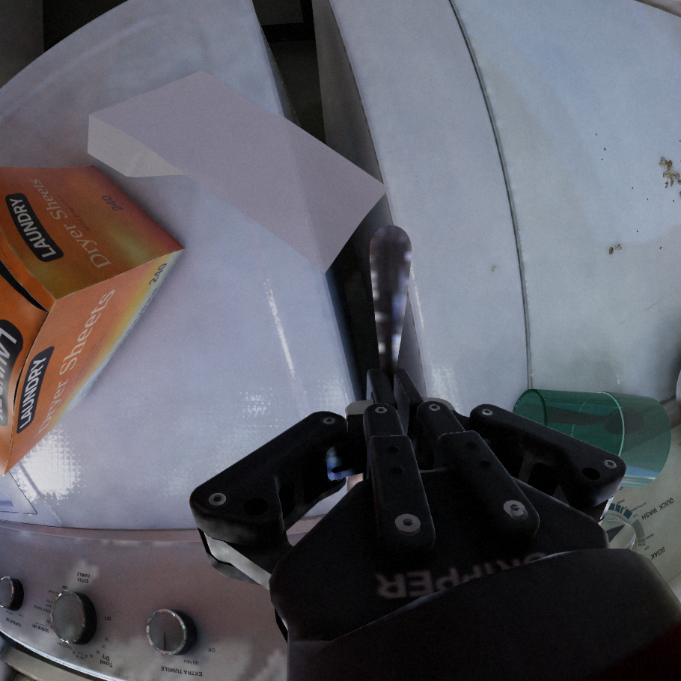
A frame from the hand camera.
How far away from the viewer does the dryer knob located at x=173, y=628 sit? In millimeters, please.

244 mm

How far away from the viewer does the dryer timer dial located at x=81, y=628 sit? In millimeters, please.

238 mm

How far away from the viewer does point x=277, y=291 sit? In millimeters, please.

256 mm

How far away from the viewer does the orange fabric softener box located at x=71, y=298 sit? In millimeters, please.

133 mm

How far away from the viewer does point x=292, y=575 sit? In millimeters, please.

61 mm

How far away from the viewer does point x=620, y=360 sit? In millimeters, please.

278 mm

